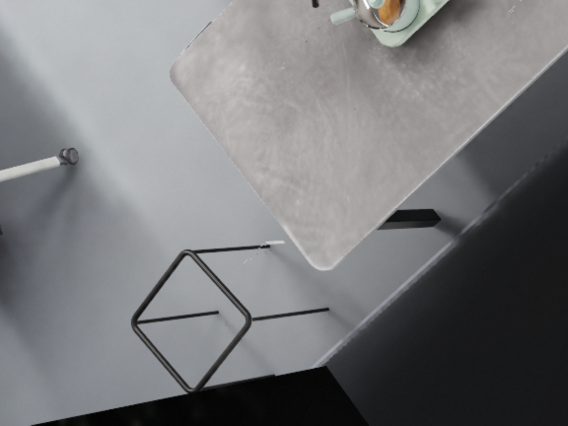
Is point (239,7) more distant from the camera than 7 feet?
(a) Yes (b) No
a
So how far away from us is the green small steamer pot at (411,15) in this picture?
(a) 23.7 feet (b) 14.3 feet
b
Tell which is farther away: point (357,328) or point (126,410).
(a) point (126,410) (b) point (357,328)
b
